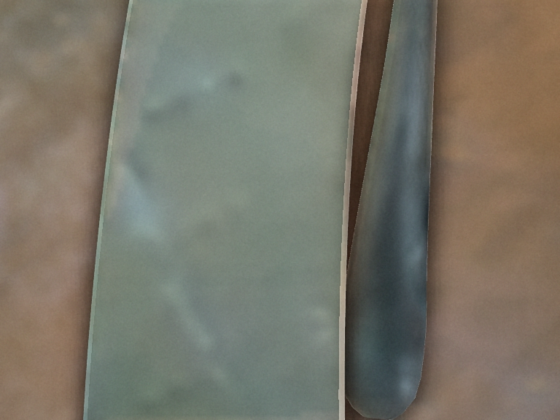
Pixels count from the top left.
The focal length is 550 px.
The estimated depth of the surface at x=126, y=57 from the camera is 11 cm.
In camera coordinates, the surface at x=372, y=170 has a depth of 11 cm.
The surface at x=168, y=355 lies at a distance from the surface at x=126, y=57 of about 6 cm.
